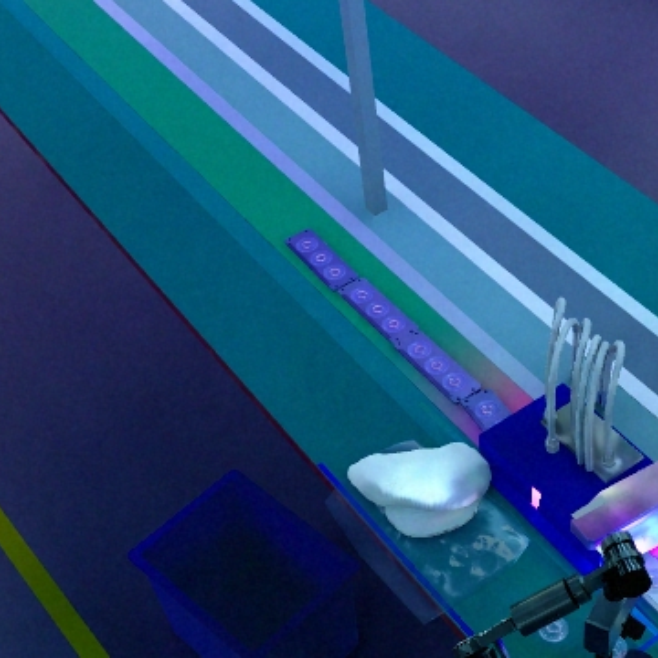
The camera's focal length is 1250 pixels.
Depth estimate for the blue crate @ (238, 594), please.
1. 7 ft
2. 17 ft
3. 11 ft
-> 3.
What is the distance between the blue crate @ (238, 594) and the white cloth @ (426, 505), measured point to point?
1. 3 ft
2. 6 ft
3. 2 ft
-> 1.
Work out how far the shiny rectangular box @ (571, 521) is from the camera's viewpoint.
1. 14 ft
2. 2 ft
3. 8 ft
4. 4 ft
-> 3.
